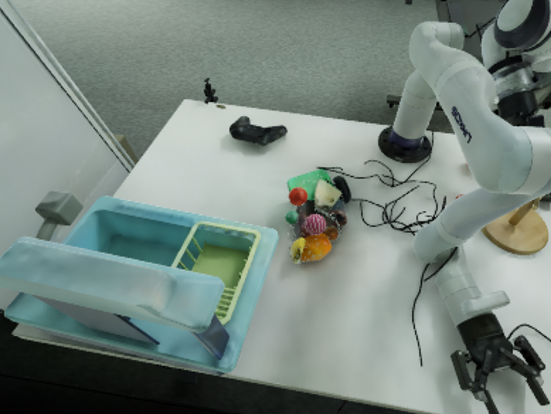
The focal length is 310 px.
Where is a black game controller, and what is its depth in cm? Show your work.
Position in the image: (244, 126)
Edge pixels: (231, 125), (280, 137)
Apparent size = √((280 − 231)² + (137 − 125)²) = 50 px
Physical size ≈ 14.5 cm
Distance from the camera = focal length × physical size / apparent size = 310 × 14.5 / 50 = 89.9 cm
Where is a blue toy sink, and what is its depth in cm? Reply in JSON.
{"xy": [97, 298], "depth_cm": 30.1}
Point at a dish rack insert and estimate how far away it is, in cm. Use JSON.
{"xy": [213, 264], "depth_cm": 63.1}
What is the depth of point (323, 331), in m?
0.61
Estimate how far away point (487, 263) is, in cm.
72.1
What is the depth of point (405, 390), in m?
0.56
